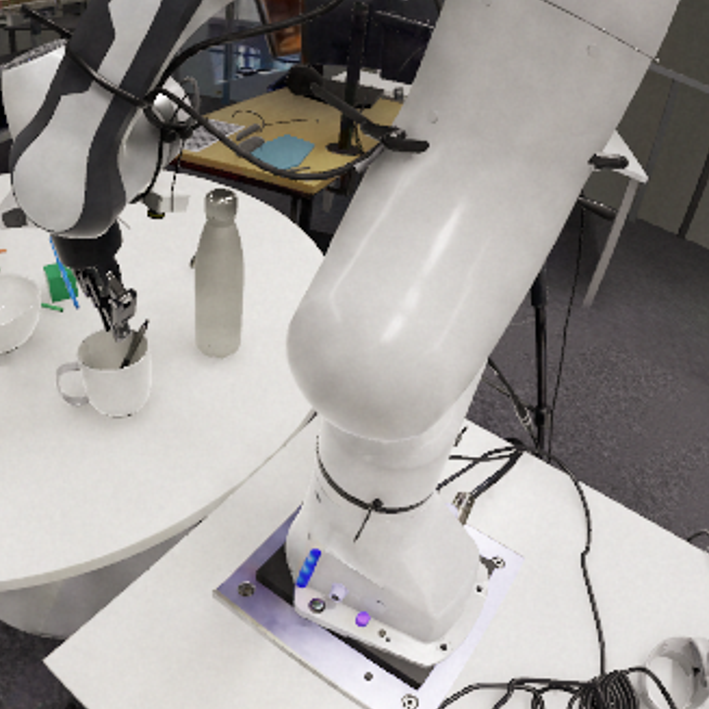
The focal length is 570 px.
the translucent bowl near [1, 328] observed depth - 68.9 centimeters
camera depth of the point at [540, 430] - 111.4 centimeters
depth at the mug near [102, 367] - 71.6 centimeters
depth at the grey bottle near [222, 319] - 77.9 centimeters
lens-to-point at [326, 150] distance - 162.1 centimeters
dist the translucent bowl near [1, 328] to the grey bottle near [222, 319] - 31.8 centimeters
nearer of the point at [571, 37] and the point at [176, 222] - the point at [571, 37]
depth reading for the point at [311, 575] - 51.5 centimeters
